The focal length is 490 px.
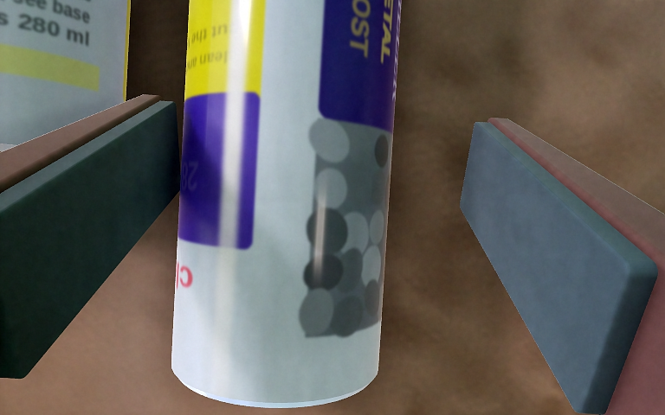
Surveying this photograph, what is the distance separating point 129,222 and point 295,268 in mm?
30

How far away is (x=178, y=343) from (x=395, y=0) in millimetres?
85

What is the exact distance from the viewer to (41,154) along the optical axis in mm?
63

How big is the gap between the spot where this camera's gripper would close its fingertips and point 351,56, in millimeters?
23

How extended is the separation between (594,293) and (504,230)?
0.092ft

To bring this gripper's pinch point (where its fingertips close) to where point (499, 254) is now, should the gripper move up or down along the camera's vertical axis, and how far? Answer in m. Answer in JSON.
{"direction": "down", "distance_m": 0.021}

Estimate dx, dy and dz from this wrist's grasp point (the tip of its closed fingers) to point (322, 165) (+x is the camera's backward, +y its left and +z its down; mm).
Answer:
(18, 0, 5)

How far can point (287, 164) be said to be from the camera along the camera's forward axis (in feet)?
0.30

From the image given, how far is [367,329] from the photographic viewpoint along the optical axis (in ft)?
0.33

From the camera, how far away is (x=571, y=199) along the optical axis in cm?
6.2

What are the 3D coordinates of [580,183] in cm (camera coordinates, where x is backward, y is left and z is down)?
(-6.5, -3.3, -0.3)

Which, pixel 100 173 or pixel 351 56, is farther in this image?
pixel 351 56

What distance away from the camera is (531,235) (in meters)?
0.07

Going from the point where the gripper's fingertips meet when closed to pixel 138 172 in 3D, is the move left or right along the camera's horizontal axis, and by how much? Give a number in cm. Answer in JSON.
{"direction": "left", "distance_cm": 3.1}

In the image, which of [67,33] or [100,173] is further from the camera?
[67,33]

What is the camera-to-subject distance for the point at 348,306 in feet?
0.32

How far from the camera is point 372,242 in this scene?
0.10 metres

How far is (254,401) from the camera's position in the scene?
9.2 centimetres

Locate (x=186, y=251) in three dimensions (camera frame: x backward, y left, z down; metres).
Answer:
(-0.099, 0.030, 0.009)

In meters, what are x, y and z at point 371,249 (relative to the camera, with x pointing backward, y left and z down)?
(-0.101, -0.008, 0.009)

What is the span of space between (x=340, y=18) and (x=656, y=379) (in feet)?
0.24

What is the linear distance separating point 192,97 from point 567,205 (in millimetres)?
72

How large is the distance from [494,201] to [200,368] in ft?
0.21

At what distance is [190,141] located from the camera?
99mm
